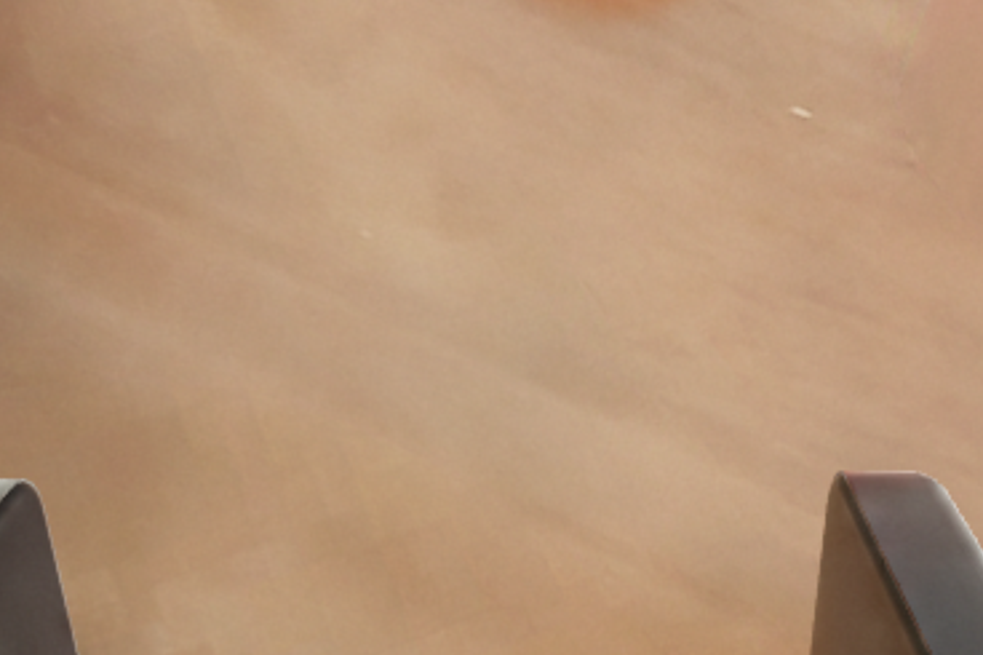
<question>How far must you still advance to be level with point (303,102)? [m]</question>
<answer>0.166</answer>
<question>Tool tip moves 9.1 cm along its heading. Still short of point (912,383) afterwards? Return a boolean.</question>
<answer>true</answer>
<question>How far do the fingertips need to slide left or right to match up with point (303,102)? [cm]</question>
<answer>4.0 to the left</answer>
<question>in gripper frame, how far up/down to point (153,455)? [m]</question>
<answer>0.053 down</answer>
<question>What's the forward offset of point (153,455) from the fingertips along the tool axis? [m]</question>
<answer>0.117</answer>
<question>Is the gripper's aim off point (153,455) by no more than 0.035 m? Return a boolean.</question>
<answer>false</answer>
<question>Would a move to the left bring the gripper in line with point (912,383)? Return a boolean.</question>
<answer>false</answer>
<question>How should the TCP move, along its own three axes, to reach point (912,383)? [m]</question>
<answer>0.073 to the right, then 0.049 down, then 0.138 forward</answer>
